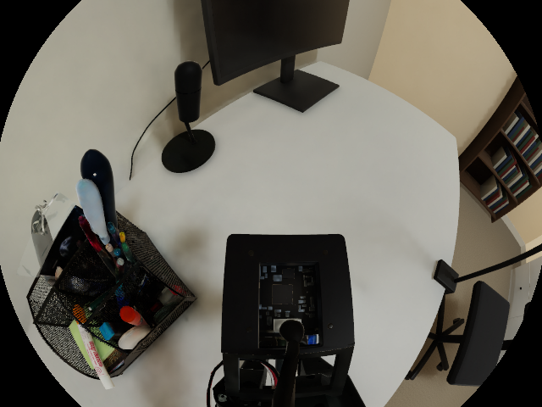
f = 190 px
### Up or down from the gripper's aim in the wrist cam: how far to the black mesh organizer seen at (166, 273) in centimeters? Format: JSON Positive means down.
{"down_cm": -3.2}

### Up or down from the gripper's aim in the wrist cam: how far to the monitor seen at (260, 36) in centimeters? Format: JSON Positive means down.
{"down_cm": -42.5}

### gripper pushed 10 centimeters where it points... still short of the monitor seen at (260, 36)? Format: JSON
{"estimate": false}

### Looking down the gripper's axis, how far ahead of the tips is the black mesh organizer in centimeters? Format: JSON
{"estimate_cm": 6.7}

